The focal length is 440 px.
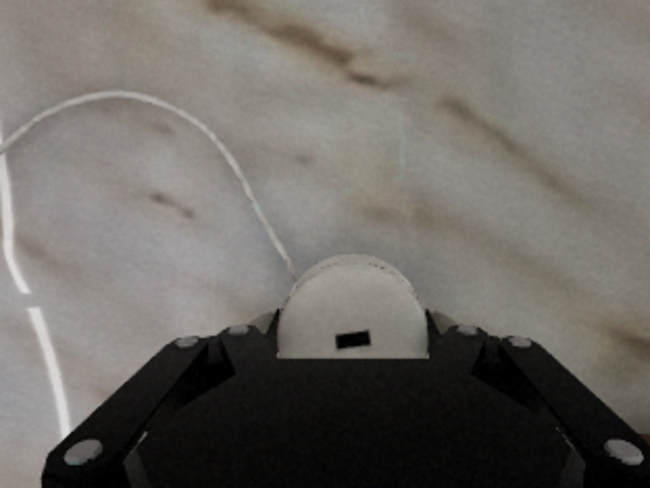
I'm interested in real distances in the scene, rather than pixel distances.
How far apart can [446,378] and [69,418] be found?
221 mm

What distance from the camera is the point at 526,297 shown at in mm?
214

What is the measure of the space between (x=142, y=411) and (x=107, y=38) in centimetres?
17.9

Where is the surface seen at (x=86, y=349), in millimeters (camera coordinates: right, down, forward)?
(-119, 50, 240)

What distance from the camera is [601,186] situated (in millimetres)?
200

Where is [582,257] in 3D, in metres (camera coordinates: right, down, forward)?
(0.128, 0.004, 0.208)

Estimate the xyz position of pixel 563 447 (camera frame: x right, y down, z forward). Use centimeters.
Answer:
(4.4, 3.5, 8.1)

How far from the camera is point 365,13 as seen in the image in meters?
0.192

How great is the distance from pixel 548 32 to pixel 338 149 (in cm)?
11.3

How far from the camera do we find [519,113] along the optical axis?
0.645ft

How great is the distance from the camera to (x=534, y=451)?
8.0 centimetres

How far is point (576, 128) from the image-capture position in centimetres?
19.6

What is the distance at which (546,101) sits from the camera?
195mm

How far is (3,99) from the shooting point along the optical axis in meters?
0.215

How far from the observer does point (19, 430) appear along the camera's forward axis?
25.2cm
